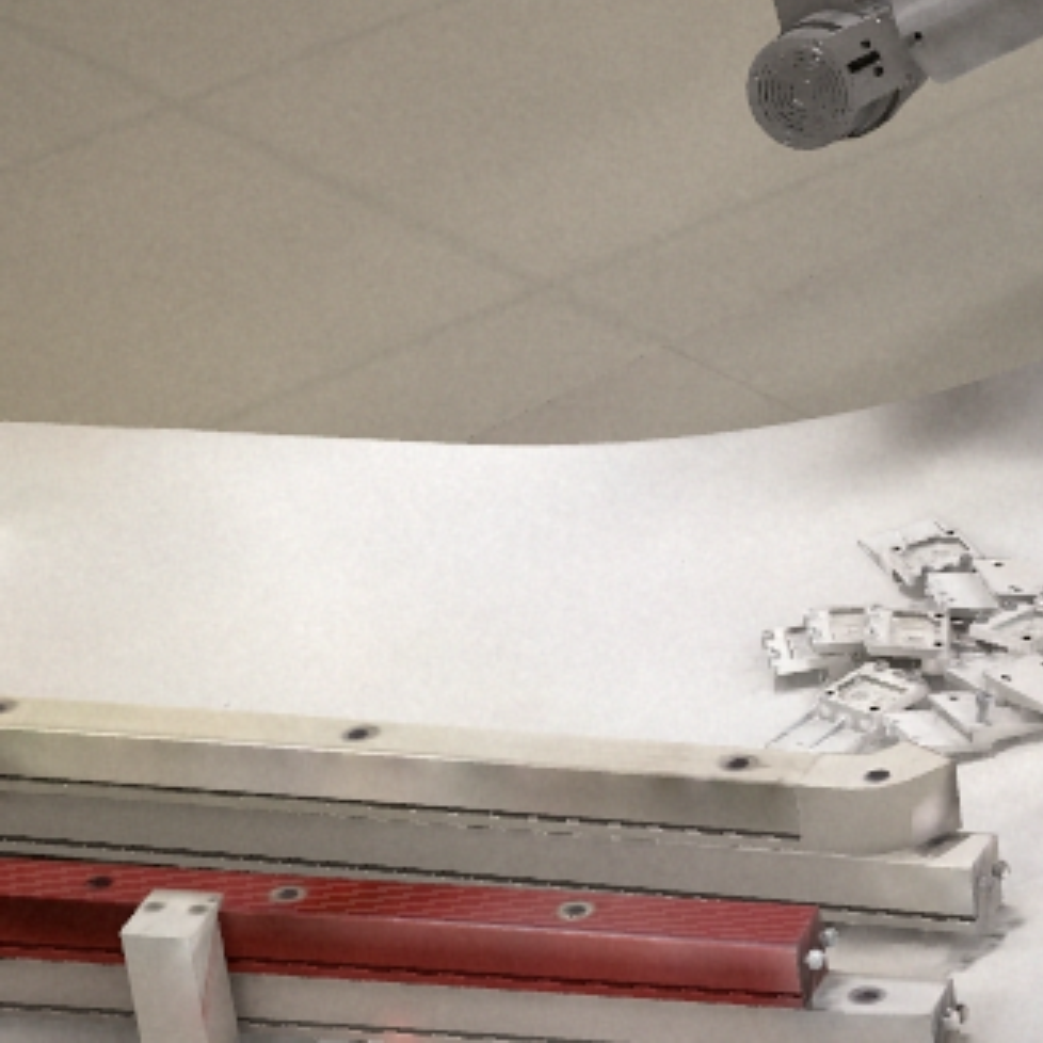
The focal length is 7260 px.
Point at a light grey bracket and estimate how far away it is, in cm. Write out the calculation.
Location: (945, 545)
Edge pixels: (877, 565), (968, 539)
Size in the image = sqrt((968 - 877)^2 + (565 - 539)^2) = 95 px
True size: about 5.2 cm
Distance = focal length * true size / size in the image = 7260 * 5.2 / 95 = 397.4 cm
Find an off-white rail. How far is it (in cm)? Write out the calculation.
Location: (132, 756)
Edge pixels: (478, 825), (483, 729)
Size in the image = sqrt((483 - 478)^2 + (825 - 729)^2) = 96 px
True size: about 4.9 cm
Distance = focal length * true size / size in the image = 7260 * 4.9 / 96 = 370.6 cm
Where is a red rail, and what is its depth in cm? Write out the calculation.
Location: (52, 910)
Edge pixels: (413, 984), (420, 883)
Size in the image = sqrt((420 - 413)^2 + (984 - 883)^2) = 101 px
True size: about 5.0 cm
Distance = focal length * true size / size in the image = 7260 * 5.0 / 101 = 359.4 cm
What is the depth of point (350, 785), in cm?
370.2
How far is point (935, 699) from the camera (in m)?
3.810
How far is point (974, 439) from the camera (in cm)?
412.5
